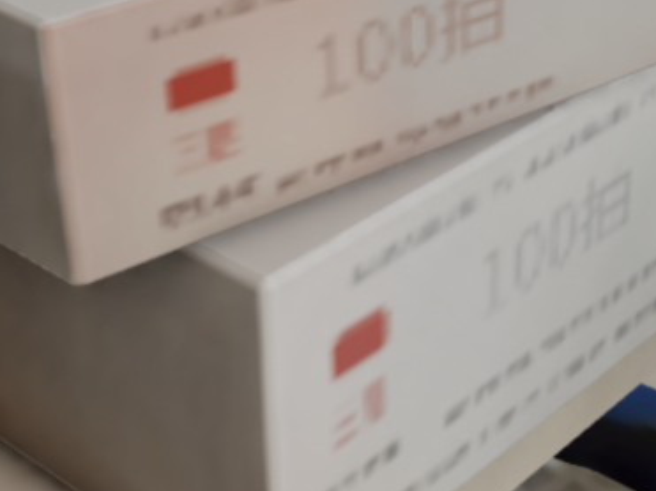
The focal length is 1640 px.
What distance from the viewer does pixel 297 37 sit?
266mm

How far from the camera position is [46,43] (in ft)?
0.782

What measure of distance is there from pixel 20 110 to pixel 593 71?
0.386ft

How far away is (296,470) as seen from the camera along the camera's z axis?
0.284 m

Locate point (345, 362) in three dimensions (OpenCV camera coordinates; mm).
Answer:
(3, 20, 284)

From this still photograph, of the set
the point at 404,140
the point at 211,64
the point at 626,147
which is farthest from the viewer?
the point at 626,147

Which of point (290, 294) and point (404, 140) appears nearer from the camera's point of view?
point (290, 294)

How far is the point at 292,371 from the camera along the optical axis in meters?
0.274

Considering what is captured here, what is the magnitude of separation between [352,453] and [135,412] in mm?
40

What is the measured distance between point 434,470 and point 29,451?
0.082 m

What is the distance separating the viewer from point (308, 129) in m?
0.275

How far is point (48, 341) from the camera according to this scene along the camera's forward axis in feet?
1.024

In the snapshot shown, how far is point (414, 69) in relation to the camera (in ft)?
0.933

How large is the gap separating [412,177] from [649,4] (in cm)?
6.5

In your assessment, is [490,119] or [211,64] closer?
[211,64]

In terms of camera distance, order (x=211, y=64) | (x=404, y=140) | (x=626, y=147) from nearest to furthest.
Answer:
(x=211, y=64) → (x=404, y=140) → (x=626, y=147)

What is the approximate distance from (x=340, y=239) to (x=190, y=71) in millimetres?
39

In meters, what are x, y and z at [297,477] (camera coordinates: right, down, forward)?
(-0.005, 0.040, 0.285)

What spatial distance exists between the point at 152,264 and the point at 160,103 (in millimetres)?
36

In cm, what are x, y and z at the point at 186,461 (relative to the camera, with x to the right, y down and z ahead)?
(-2.5, 3.9, 29.5)

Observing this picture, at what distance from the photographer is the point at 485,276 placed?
0.308 metres

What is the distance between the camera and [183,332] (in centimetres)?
28.1
